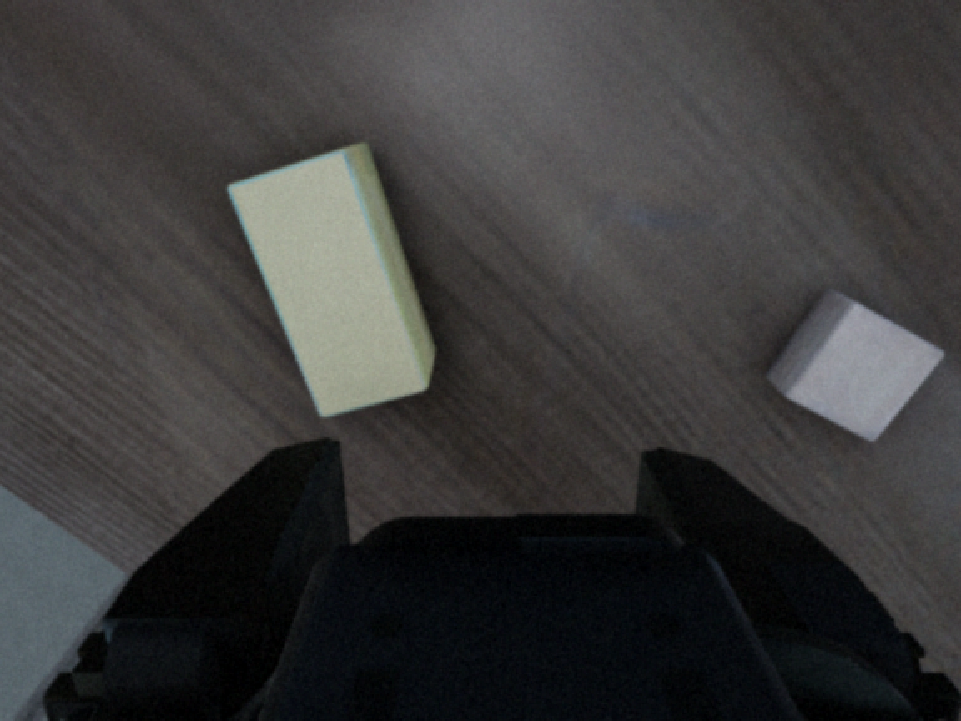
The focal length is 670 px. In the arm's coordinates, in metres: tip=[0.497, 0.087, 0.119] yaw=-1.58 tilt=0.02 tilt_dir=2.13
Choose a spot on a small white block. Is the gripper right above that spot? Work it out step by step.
Small white block: pixel (870, 359)
Where the gripper would land: (491, 354)
Error right in the picture ≈ 0.098 m
Error up in the picture ≈ 0.006 m
Picture right, in the arm's axes = (cos(yaw), sin(yaw)) = (cos(-1.58), sin(-1.58)) = (-0.009, -1.000)
Picture up, in the arm's axes = (-sin(yaw), cos(yaw)) = (1.000, -0.009)
Move = error right * picture right + error up * picture up = 0.098 * (-0.009, -1.000) + 0.006 * (1.000, -0.009) = (0.005, -0.098) m
Goal = tip + move = (0.497, 0.087) + (0.005, -0.098) = (0.502, -0.011) m
Distance to move = sqrt(0.005^2 + (-0.098)^2) = 0.098 m
Lined up (within 0.02 m)? 0.098 >= 0.02, so no
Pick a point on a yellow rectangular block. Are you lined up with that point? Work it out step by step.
Yellow rectangular block: pixel (341, 237)
Where the gripper would land: (491, 354)
Error right in the picture ≈ -0.034 m
Error up in the picture ≈ 0.039 m
Picture right, in the arm's axes = (cos(yaw), sin(yaw)) = (cos(-1.58), sin(-1.58)) = (-0.009, -1.000)
Picture up, in the arm's axes = (-sin(yaw), cos(yaw)) = (1.000, -0.009)
Move = error right * picture right + error up * picture up = -0.034 * (-0.009, -1.000) + 0.039 * (1.000, -0.009) = (0.039, 0.034) m
Goal = tip + move = (0.497, 0.087) + (0.039, 0.034) = (0.536, 0.121) m
Distance to move = sqrt(0.039^2 + 0.034^2) = 0.052 m
Lined up (within 0.02 m)? 0.052 >= 0.02, so no
